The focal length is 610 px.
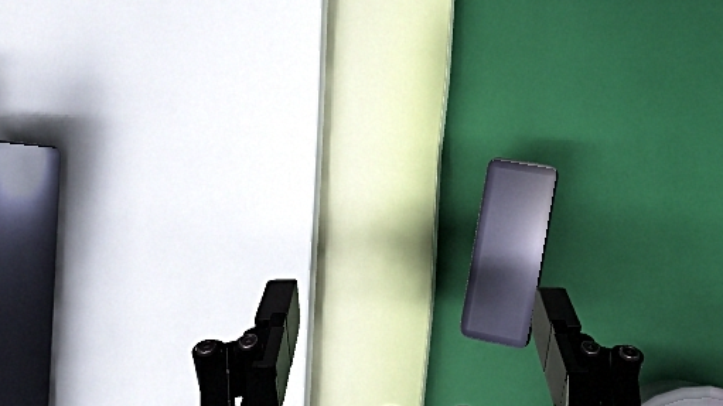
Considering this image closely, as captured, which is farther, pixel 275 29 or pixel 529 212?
pixel 275 29

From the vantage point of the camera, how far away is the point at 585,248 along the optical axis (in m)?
0.29

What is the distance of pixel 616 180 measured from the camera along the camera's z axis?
28.8cm

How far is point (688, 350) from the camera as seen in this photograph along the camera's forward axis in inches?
11.13

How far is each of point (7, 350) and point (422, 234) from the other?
0.18 meters

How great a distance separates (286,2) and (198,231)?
0.11 m

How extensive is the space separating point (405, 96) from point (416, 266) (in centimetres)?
8.0

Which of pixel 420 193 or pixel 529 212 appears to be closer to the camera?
pixel 529 212

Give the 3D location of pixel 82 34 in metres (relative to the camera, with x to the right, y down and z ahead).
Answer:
(-0.128, -0.079, 0.301)

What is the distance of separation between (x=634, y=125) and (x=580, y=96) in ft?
0.10

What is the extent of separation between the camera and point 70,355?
305 mm

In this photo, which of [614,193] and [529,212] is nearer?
[529,212]

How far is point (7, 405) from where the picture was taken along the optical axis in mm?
278

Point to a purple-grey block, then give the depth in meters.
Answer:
(501,212), 0.235 meters

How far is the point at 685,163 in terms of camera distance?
28.1cm

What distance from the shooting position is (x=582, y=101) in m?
0.29

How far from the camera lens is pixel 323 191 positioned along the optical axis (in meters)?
0.30

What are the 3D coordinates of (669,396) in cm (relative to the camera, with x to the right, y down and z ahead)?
(13.0, 8.1, 24.4)
